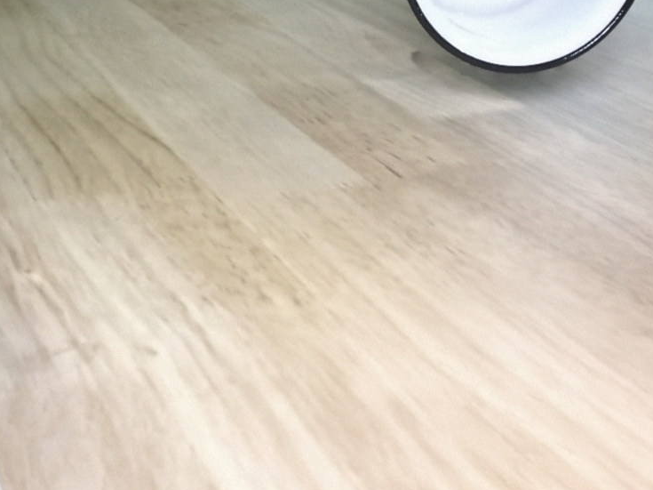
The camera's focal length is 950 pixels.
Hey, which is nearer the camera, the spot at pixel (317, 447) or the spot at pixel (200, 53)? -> The spot at pixel (317, 447).
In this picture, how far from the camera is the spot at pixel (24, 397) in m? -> 0.211 meters.
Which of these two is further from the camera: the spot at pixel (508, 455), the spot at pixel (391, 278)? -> The spot at pixel (391, 278).
